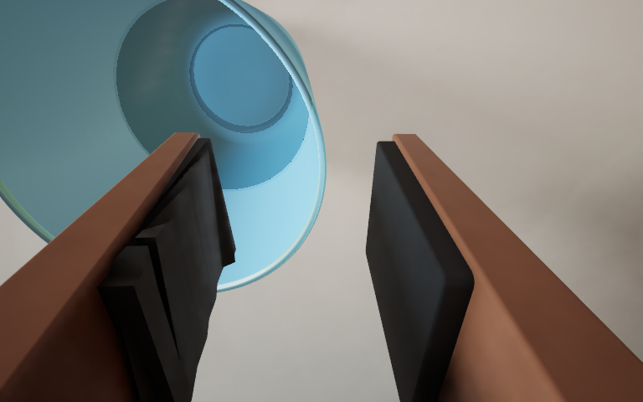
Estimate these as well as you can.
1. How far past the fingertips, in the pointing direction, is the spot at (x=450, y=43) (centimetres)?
Approximately 8.7 centimetres
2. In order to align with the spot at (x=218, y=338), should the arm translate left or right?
Left
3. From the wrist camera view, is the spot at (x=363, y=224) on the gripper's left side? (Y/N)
N
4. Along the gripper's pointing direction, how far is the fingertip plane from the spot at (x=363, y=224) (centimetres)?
Approximately 9.0 centimetres
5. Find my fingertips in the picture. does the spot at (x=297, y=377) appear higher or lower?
Lower
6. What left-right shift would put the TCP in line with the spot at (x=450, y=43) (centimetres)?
Right by 5.8 centimetres
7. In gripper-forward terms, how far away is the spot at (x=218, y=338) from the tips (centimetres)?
Approximately 9.8 centimetres
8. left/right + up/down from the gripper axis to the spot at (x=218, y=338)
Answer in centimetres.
Left by 5.9 centimetres and down by 16.2 centimetres
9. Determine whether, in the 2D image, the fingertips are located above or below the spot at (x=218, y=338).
Above
